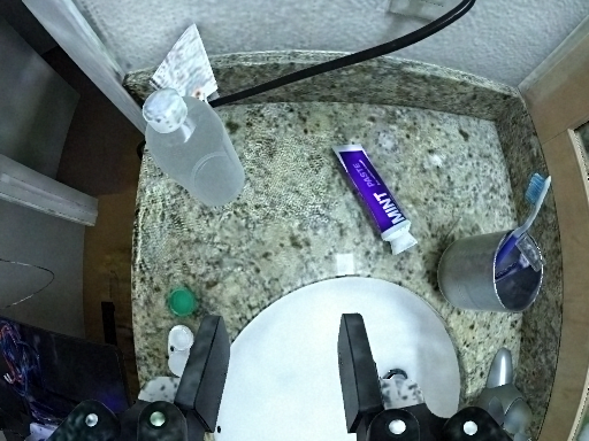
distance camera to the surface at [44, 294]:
825 mm
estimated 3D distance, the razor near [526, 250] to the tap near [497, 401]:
219 mm
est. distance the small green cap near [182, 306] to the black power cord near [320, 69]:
277 mm
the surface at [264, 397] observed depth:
356 mm
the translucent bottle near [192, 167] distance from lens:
187 mm
